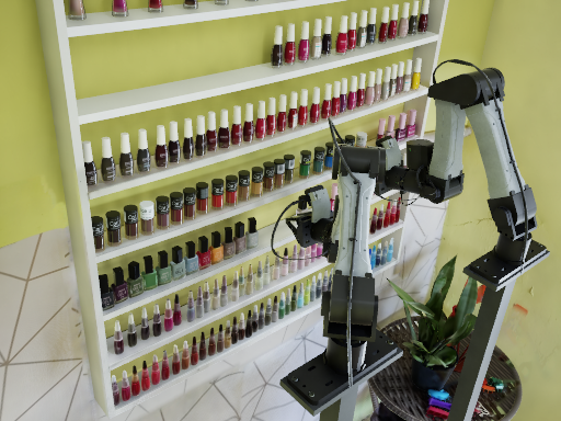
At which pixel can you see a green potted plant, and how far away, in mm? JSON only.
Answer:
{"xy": [424, 353], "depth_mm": 1867}

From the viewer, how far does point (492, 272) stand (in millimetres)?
1215

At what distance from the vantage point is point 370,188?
3.347ft

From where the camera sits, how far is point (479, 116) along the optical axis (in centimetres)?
119.9

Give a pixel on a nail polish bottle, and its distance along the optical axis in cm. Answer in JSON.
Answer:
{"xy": [361, 89], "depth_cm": 145.8}

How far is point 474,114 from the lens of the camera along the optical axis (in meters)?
1.203

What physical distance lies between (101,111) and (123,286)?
393 millimetres

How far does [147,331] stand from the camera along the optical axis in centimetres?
133.7

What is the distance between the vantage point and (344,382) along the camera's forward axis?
0.943 m

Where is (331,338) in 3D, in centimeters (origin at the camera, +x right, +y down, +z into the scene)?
(8.1, 20.2, 94.3)

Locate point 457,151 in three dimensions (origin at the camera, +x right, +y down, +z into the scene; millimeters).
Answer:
(387, -128, 1306)

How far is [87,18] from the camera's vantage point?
3.187 feet

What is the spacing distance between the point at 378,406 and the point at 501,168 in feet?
3.749

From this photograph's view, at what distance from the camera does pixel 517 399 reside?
1905 millimetres

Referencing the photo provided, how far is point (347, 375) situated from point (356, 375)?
0.050ft

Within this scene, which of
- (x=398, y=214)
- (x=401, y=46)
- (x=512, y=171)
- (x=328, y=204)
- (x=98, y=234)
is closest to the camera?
(x=98, y=234)

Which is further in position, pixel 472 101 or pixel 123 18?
pixel 472 101

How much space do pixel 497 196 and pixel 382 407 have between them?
110.4cm

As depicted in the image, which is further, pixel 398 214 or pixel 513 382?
pixel 513 382
